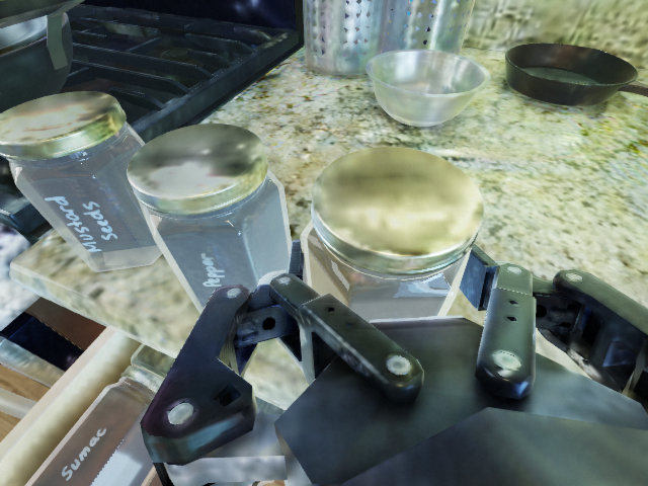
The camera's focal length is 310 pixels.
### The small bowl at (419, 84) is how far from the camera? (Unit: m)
Approximately 0.412m.

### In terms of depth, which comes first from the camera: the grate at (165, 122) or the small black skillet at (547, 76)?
The grate.

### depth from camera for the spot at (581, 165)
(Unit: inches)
Approximately 12.6in.

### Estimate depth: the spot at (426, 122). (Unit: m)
Approximately 0.348m.

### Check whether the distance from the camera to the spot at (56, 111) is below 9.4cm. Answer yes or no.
No.

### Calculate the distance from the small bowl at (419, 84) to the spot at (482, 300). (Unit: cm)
Approximately 36.9cm.

